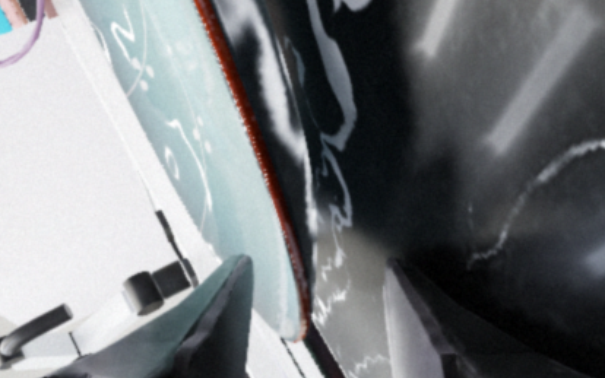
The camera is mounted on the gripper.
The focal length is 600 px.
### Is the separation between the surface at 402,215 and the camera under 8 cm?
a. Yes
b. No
b

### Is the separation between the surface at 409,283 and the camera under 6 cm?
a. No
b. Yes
a

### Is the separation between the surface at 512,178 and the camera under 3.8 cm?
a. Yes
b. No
b

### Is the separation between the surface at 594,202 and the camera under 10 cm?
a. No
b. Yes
b

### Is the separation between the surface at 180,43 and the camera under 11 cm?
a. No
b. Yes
a

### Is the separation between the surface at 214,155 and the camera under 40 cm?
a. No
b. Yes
b

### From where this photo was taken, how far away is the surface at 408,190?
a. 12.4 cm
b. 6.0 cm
a

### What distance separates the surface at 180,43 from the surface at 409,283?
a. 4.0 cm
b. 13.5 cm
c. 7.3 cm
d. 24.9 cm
b

